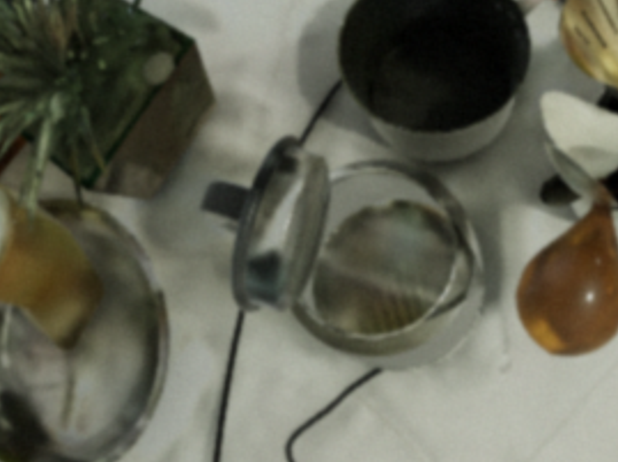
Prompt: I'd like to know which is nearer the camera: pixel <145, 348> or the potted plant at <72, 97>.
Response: The potted plant at <72, 97>

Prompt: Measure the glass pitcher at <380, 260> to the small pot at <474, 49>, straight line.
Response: 0.250 m

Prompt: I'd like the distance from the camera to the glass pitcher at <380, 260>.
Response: 0.577 m

